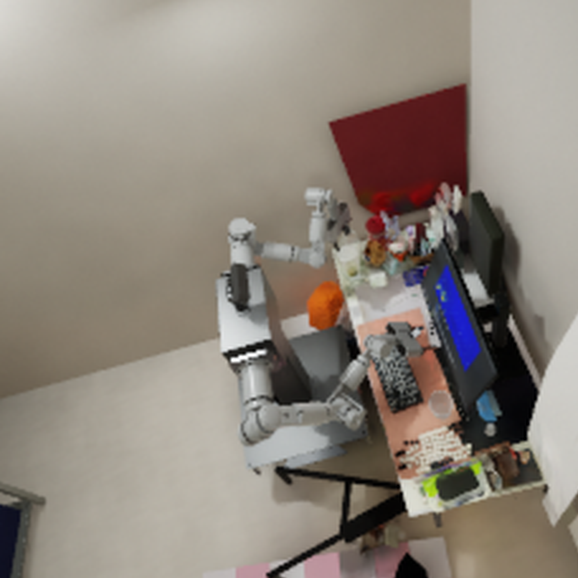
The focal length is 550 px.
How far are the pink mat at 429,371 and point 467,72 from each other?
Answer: 1.22 meters
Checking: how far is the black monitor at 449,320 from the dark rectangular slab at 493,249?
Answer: 0.32 meters
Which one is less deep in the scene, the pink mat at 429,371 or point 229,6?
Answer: Point 229,6
